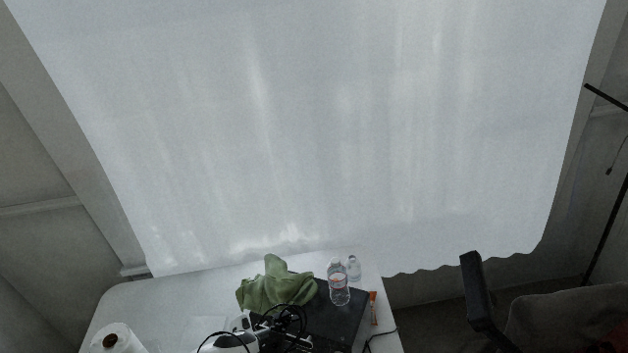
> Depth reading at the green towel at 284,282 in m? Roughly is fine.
1.2
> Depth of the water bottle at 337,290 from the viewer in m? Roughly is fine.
1.2
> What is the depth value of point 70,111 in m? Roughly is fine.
1.2
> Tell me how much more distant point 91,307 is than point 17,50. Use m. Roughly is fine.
0.8
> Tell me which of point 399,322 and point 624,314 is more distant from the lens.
point 399,322
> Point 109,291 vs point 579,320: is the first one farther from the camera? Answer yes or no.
yes
